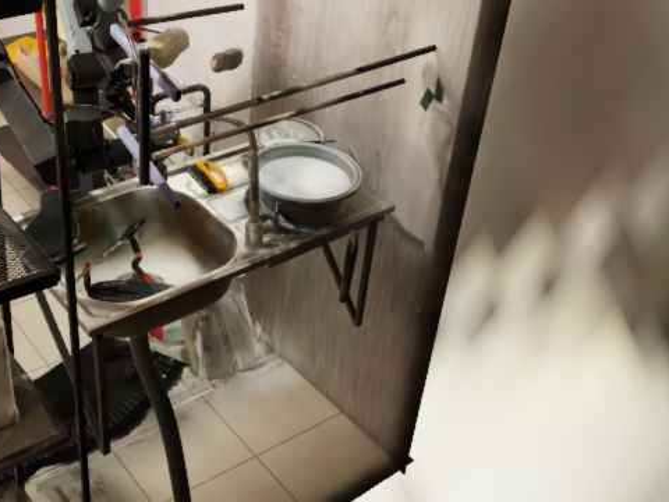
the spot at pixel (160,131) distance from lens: 5 feet
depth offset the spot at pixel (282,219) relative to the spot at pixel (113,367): -2 feet
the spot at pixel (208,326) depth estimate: 8 feet
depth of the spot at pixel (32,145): 5 feet
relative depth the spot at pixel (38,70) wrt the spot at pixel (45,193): 3 feet
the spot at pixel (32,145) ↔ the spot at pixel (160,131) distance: 1 foot
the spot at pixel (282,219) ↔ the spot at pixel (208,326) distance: 2 feet
